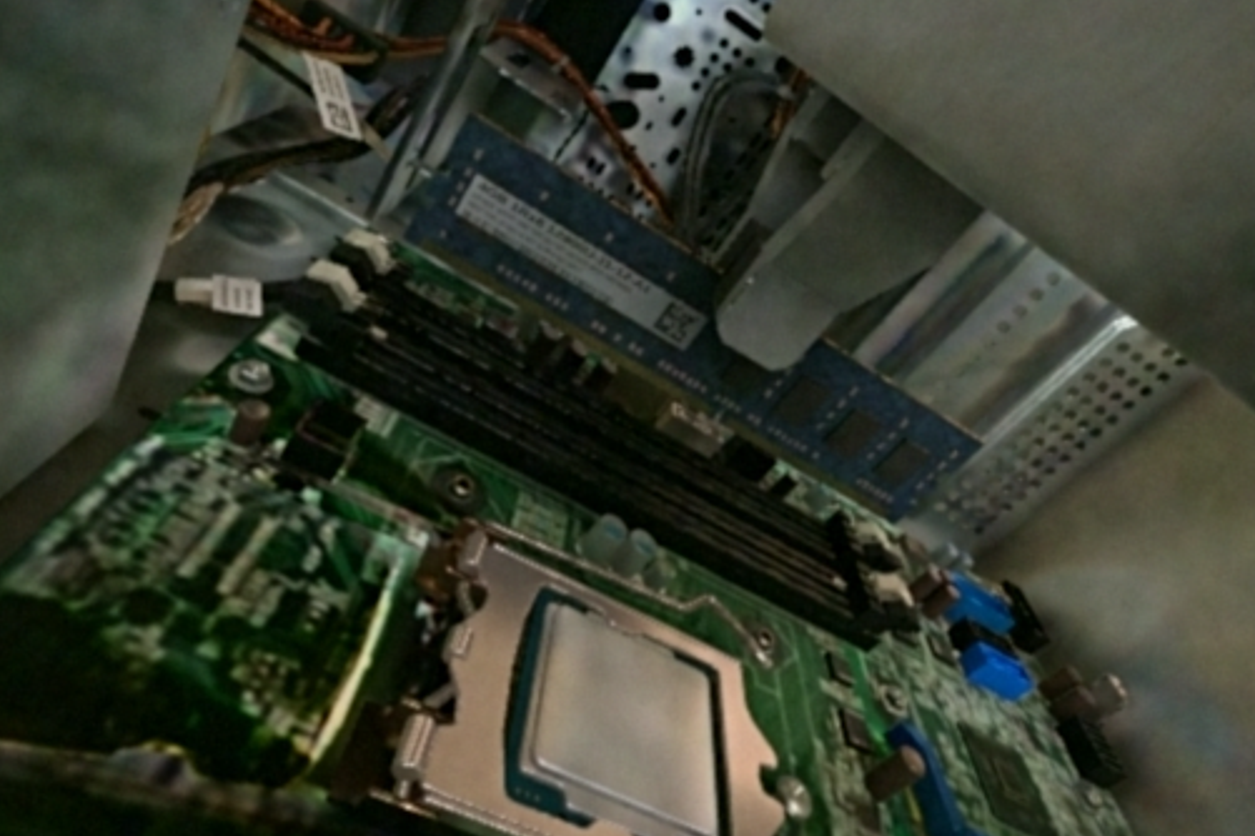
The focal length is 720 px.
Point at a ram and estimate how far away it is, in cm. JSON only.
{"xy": [484, 214], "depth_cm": 14.2}
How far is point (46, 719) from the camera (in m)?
0.08
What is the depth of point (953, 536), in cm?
27.3
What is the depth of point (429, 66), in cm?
32.4
